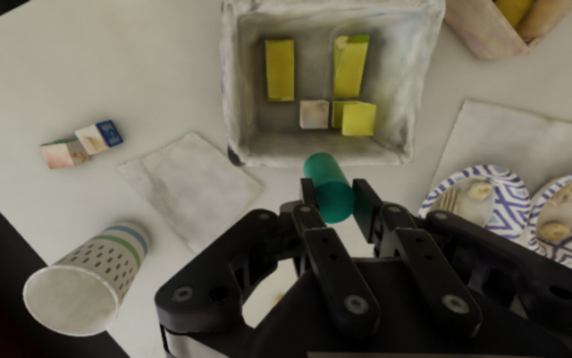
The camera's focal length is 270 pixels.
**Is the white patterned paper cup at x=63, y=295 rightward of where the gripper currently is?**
No

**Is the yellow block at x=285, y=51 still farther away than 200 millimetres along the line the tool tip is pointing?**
No

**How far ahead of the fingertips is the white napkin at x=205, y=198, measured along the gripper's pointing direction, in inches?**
Roughly 7 inches.

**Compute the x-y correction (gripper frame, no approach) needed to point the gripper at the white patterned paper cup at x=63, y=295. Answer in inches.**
Go 11 inches to the left and 6 inches down.

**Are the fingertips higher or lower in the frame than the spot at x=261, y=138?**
In the frame, the fingertips appear lower than the spot at x=261, y=138.

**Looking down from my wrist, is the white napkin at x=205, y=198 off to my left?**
Yes

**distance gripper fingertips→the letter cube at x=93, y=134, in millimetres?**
276 millimetres.

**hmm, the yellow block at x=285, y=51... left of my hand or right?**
Going by the photo, left.

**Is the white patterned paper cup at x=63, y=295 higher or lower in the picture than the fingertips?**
The white patterned paper cup at x=63, y=295 is lower in the picture.

